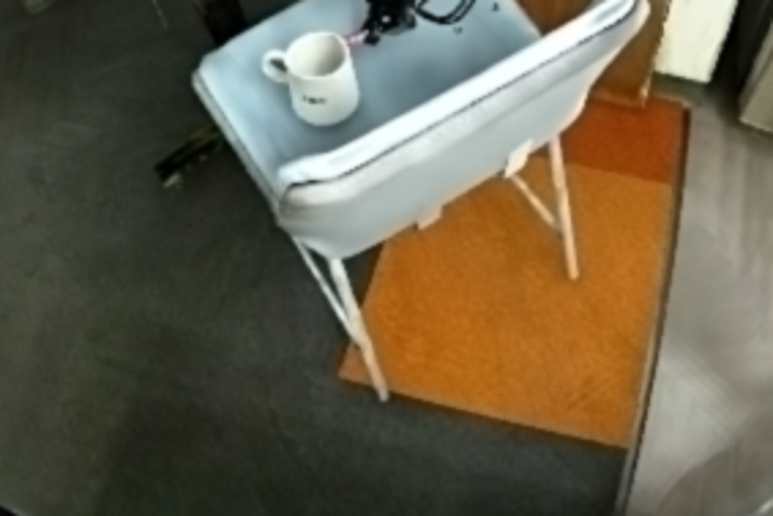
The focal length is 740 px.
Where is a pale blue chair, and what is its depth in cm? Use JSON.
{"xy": [430, 113], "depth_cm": 68.0}
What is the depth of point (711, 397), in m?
1.38
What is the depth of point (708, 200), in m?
1.56
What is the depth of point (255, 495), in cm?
143.5
